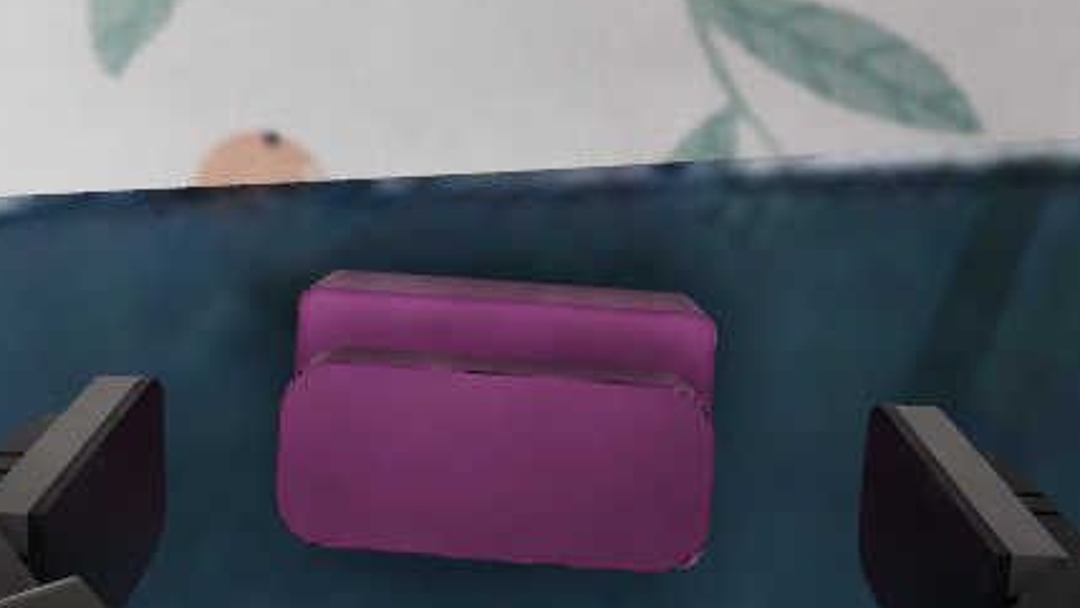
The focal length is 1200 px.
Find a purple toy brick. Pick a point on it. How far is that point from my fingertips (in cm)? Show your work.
Where the fingertips would meet: at (510, 445), depth ≈ 15.2 cm
Purple toy brick: at (430, 467), depth ≈ 16.0 cm
Ahead = object depth - fingertip depth = 16.0 - 15.2 = 0.8 cm
Right of the fingertips ≈ -1.0 cm
Down from the fingertips ≈ 0.5 cm
Distance = sqrt(ahead^2 + right^2 + down^2) = sqrt(0.8^2 + (-1.0)^2 + 0.5^2) = 1.4 cm
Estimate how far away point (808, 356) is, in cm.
19.4
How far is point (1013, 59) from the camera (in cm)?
19.1
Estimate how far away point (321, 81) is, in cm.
19.6
